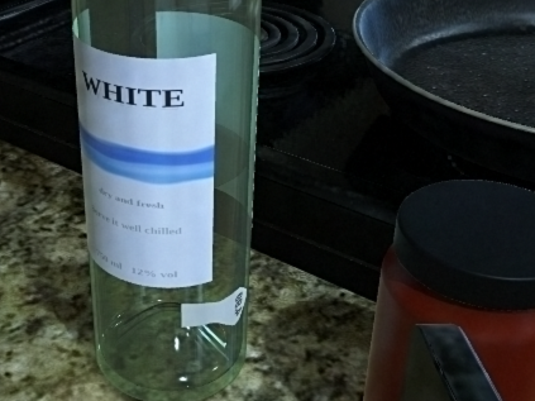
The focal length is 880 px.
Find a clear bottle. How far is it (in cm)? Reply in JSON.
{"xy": [191, 192], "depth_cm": 35.3}
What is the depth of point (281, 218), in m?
0.501
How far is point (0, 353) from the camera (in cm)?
44.9
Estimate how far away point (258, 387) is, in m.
0.423
